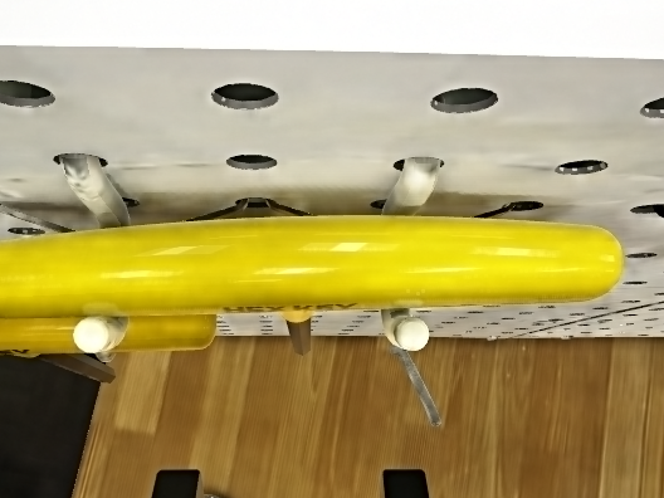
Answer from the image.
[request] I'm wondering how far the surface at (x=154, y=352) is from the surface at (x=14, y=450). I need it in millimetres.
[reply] The surface at (x=154, y=352) lies at a distance from the surface at (x=14, y=450) of about 829 millimetres.
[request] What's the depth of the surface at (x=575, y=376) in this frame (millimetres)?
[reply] Seen from the camera, the surface at (x=575, y=376) lies at a depth of 477 millimetres.
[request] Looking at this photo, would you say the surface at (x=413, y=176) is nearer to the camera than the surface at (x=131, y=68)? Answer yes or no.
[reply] no
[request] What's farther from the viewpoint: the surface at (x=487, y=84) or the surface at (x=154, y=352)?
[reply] Of the surface at (x=487, y=84) and the surface at (x=154, y=352), the one sitting further away is the surface at (x=154, y=352).
